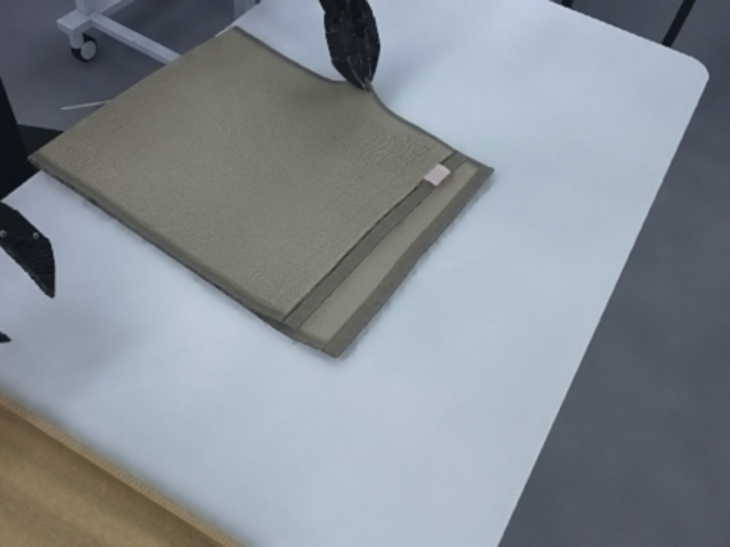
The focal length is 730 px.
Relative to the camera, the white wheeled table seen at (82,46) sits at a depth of 81.3 inches.
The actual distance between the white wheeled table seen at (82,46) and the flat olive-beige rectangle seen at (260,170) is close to 59.2 inches.
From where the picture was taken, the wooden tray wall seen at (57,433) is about 23.6 inches away.
